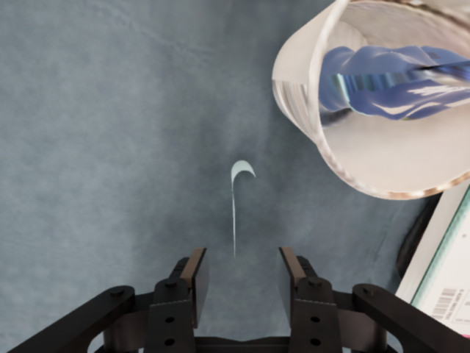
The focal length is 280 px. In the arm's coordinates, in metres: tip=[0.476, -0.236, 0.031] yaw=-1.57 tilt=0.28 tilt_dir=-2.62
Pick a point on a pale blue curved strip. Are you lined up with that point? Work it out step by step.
Pale blue curved strip: pixel (238, 168)
Spot straight below the gripper: (234, 232)
Gap right in the picture: about 0.004 m
Gap up in the picture: about 0.044 m
Picture right, in the arm's axes = (cos(yaw), sin(yaw)) = (cos(-1.57), sin(-1.57)) = (0.001, -1.000)
Picture up, in the arm's axes = (-sin(yaw), cos(yaw)) = (1.000, 0.001)
Move = gap right * picture right + gap up * picture up = 0.004 * (0.001, -1.000) + 0.044 * (1.000, 0.001) = (0.044, -0.004) m
Goal = tip + move = (0.476, -0.236) + (0.044, -0.004) = (0.520, -0.240) m
Length of the move = sqrt(0.044^2 + (-0.004)^2) = 0.044 m
Lined up (within 0.02 m)? 0.044 >= 0.02, so no
